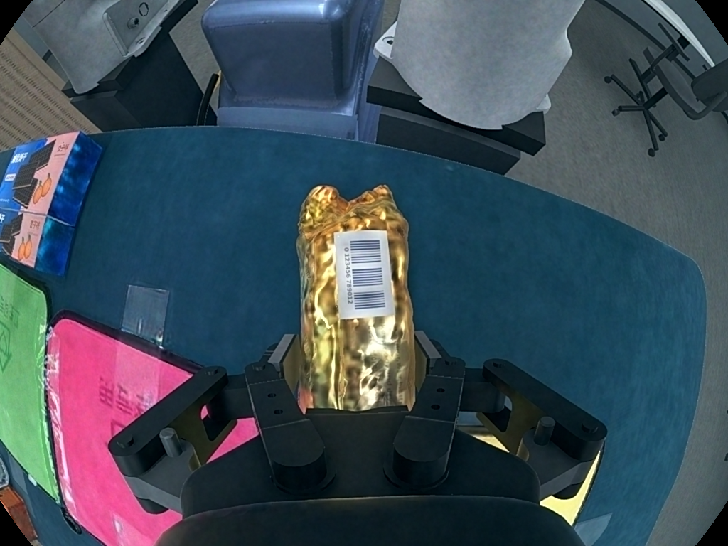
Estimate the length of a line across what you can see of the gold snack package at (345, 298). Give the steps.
Real size ≈ 5.0 cm
Edge pixels: (300, 299), (410, 298)
Apparent size = sqrt((410 - 300)^2 + (299 - 298)^2) = 110 px
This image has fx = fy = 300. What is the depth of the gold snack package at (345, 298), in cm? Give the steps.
Depth = focal length * real size / apparent size = 300 * 5.0 / 110 = 13.6 cm
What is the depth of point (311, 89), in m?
0.375
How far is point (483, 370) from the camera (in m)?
0.103
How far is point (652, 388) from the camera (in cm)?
20.6
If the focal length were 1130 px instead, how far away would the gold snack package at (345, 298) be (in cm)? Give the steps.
Depth = focal length * real size / apparent size = 1130 * 5.0 / 110 = 51.4 cm
